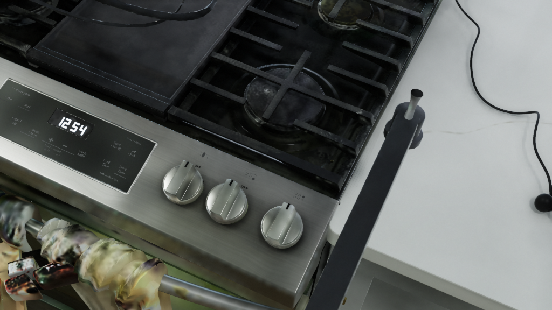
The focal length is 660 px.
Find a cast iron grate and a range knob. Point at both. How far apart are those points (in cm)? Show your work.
Cast iron grate: at (344, 145), depth ~ 88.0 cm
Range knob: at (177, 187), depth ~ 82.2 cm
Offset in the image plane ~ 22.1 cm
Depth offset = 88.0 - 82.2 = 5.8 cm
Distance = sqrt(offset in the image plane**2 + depth offset**2) = sqrt(22.1**2 + 5.8**2) = 22.8 cm
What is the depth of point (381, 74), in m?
1.011
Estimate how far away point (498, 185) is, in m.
0.887
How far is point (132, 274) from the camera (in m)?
0.907
